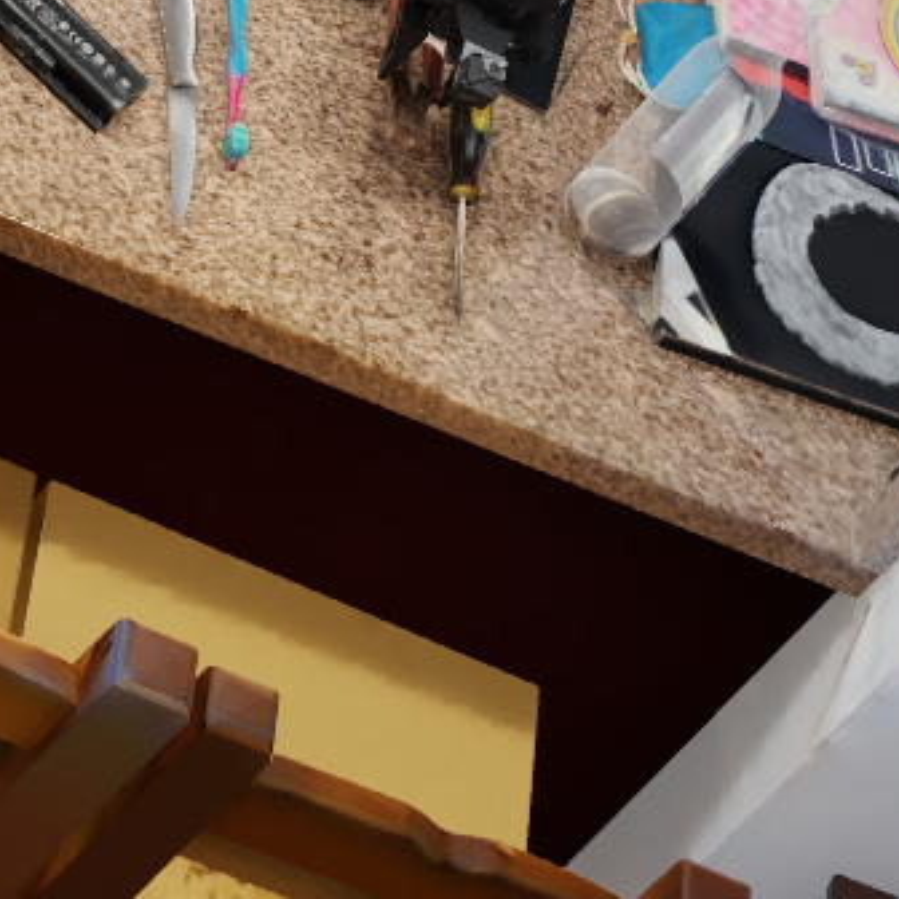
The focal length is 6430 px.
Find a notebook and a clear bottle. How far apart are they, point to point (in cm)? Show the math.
Notebook: pixel (844, 151), depth ≈ 442.0 cm
Clear bottle: pixel (622, 220), depth ≈ 422.4 cm
Gap across the image ≈ 15.9 cm
Depth gap = 442.0 - 422.4 = 19.6 cm
Straight-line distance = √(gap across the image² + depth gap²) = √(15.9² + 19.6²) = 25.2 cm
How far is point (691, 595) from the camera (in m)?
4.58
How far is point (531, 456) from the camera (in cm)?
414.7
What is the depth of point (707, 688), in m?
4.66
